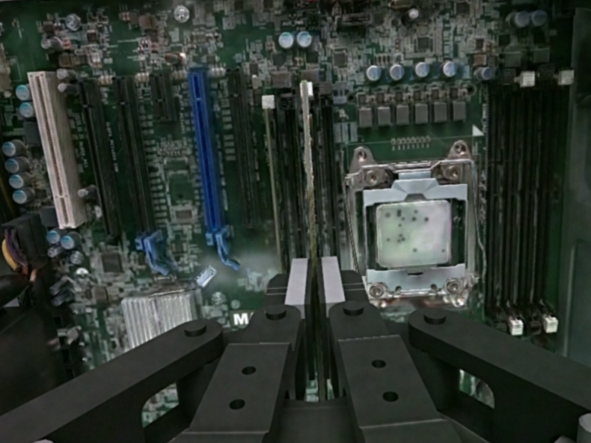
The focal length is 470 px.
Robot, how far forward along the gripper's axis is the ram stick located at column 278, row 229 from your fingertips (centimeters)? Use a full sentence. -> Along where the gripper points, the separation between its tips and the ram stick located at column 278, row 229 is 9.5 centimeters.
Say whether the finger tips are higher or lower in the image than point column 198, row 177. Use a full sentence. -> In the image, the finger tips appear lower than point column 198, row 177.
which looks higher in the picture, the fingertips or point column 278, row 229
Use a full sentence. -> Point column 278, row 229 is higher in the picture.
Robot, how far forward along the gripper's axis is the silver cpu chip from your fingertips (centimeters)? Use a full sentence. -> Along where the gripper points, the separation between its tips and the silver cpu chip is 12.0 centimeters.
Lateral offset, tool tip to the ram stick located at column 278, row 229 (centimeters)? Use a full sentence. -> The lateral move that lines the hand up with the ram stick located at column 278, row 229 is 1.9 centimeters to the left.
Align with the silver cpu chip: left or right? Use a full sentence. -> The silver cpu chip lies to the gripper's right.
